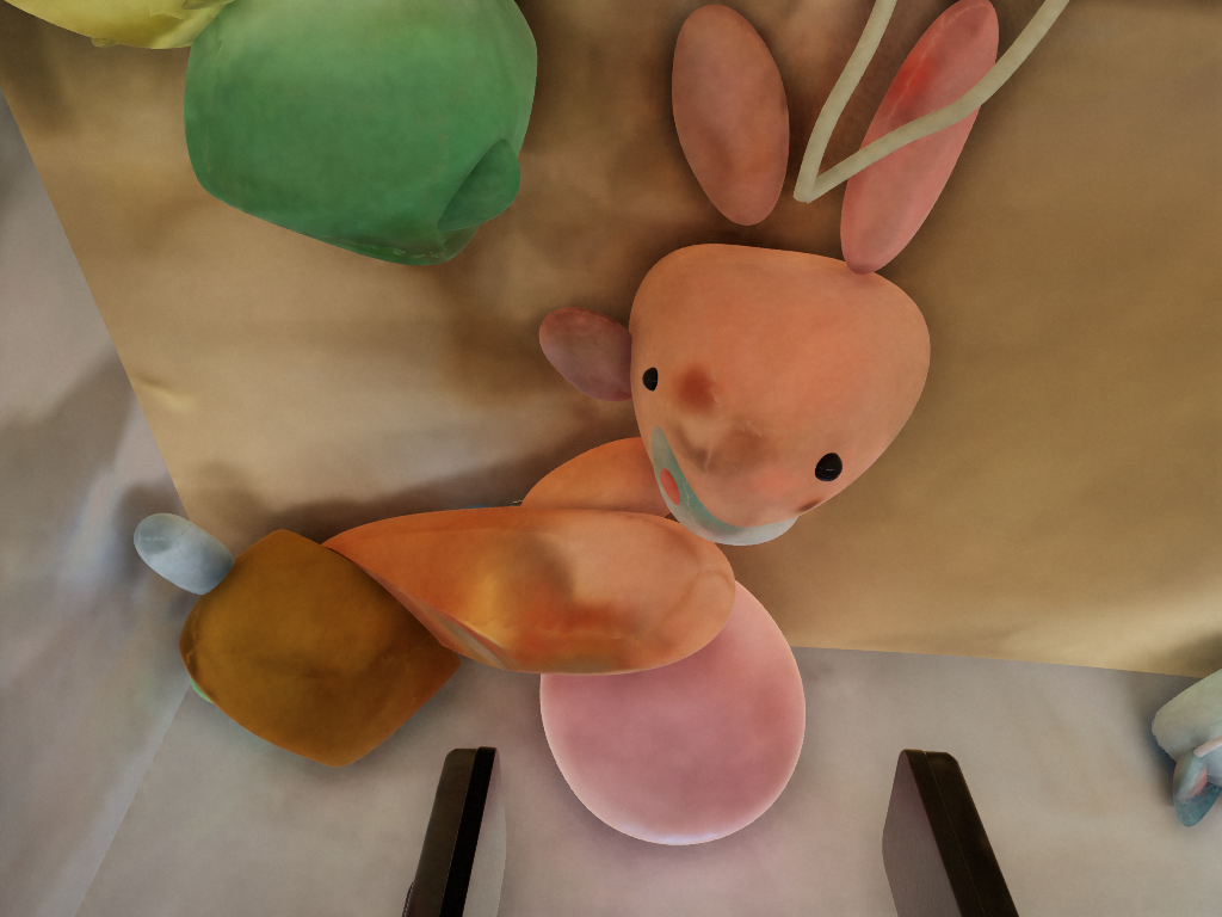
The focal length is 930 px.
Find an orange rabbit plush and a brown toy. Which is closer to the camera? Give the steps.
Orange rabbit plush: pixel (733, 386), depth: about 9.6 cm
Brown toy: pixel (309, 639), depth: about 14.0 cm
Compare the depths: 9.6 < 14.0
Closer: orange rabbit plush
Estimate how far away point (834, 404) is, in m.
0.097
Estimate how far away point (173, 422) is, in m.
0.146
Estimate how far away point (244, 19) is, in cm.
6.8
